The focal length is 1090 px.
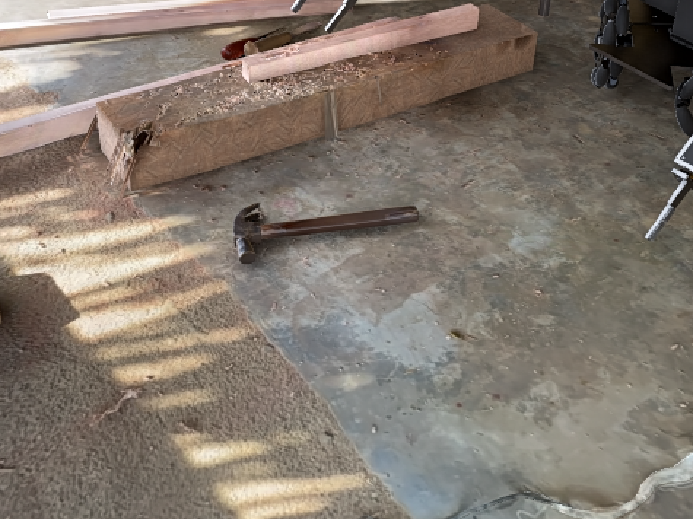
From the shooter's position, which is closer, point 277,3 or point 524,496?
point 524,496

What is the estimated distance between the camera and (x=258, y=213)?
1.781m

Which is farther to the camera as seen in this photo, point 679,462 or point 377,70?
point 377,70

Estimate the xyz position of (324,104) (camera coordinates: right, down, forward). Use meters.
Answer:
(-0.039, -0.276, 1.941)

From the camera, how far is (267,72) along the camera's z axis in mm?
1956

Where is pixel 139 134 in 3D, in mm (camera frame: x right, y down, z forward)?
(-346, -208, 1826)

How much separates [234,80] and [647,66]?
0.728 meters

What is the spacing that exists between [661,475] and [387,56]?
997mm

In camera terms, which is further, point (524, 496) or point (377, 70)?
point (377, 70)

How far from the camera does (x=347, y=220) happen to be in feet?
5.736

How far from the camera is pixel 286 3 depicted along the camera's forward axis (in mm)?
2360

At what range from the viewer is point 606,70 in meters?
2.024

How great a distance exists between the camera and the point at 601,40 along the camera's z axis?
79.09 inches

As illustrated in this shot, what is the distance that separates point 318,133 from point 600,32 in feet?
1.922

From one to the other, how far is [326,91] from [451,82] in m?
0.292

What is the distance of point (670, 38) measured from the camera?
6.542ft

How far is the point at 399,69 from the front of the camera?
6.589 feet
